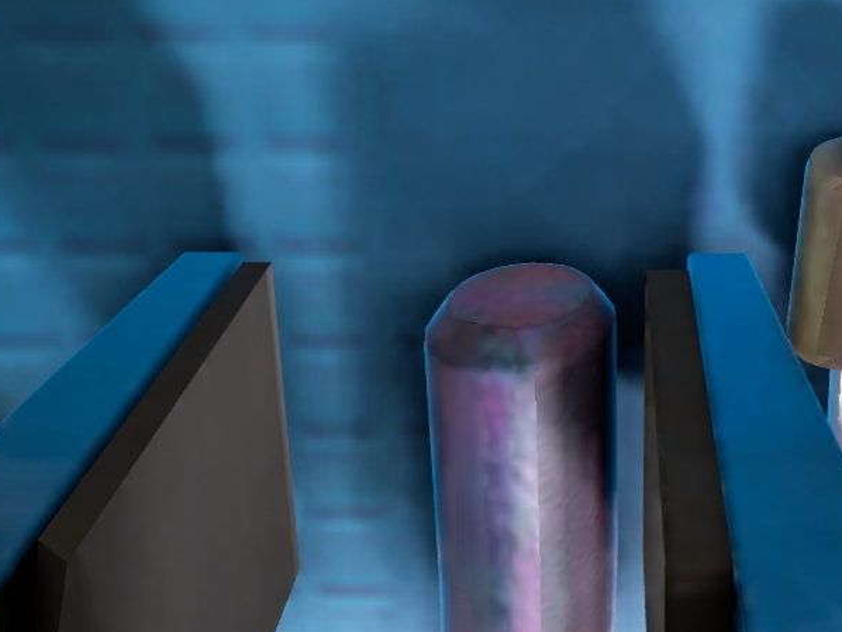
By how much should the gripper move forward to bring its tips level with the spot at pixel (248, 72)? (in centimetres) 0.5 cm
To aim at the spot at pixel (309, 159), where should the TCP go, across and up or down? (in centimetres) Left 1.1 cm; up 1.7 cm
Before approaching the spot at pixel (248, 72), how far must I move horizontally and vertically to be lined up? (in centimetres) Left 1.5 cm; up 2.4 cm
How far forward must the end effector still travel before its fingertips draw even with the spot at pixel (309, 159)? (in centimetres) 0.6 cm
